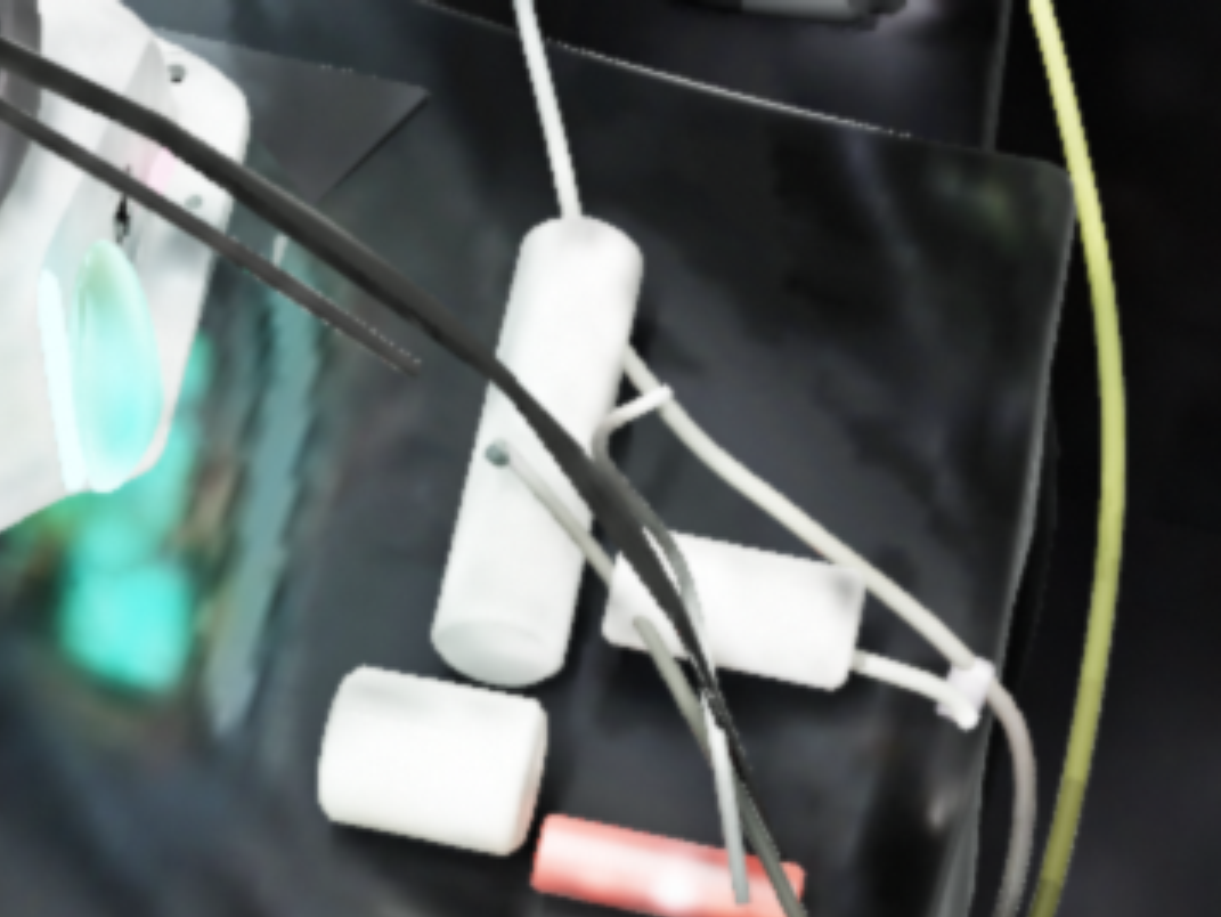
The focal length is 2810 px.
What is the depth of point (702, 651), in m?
0.735
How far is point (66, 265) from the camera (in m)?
0.809
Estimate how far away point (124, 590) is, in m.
0.828
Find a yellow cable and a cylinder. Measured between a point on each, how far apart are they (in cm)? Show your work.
Yellow cable: pixel (1048, 891), depth ≈ 81.7 cm
Cylinder: pixel (412, 764), depth ≈ 75.0 cm
Gap in the image plane ≈ 19.0 cm
Depth gap = 81.7 - 75.0 = 6.7 cm
Total distance = sqrt(gap in the image plane^2 + depth gap^2) = sqrt(19.0^2 + 6.7^2) = 20.1 cm
